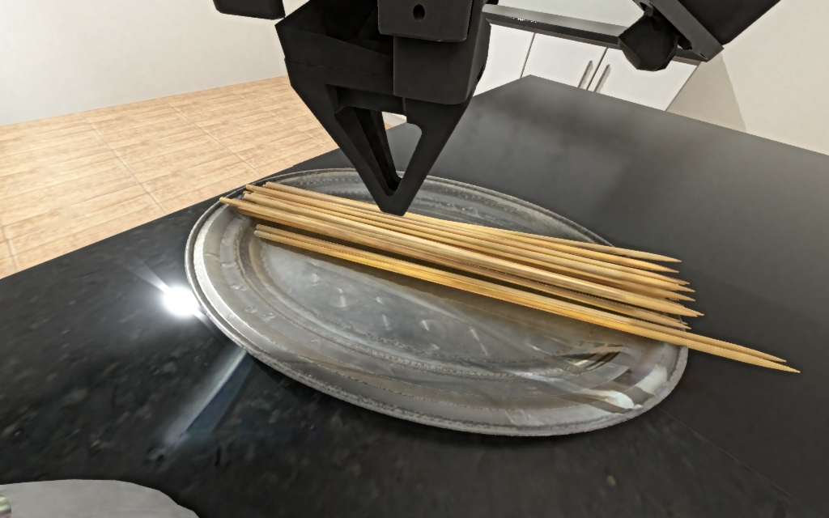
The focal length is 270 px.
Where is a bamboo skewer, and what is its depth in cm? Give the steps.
Position in the image: (443, 259)
Edges: (219, 198), (690, 328)
Span in pixels = √((690 − 219)² + (328 − 198)²) = 489 px
True span ≈ 32.6 cm
Depth = focal length × true span ÷ span in pixels = 270 × 32.6 ÷ 489 = 18.0 cm
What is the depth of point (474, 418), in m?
0.122
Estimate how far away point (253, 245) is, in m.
0.201
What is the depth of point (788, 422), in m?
0.150
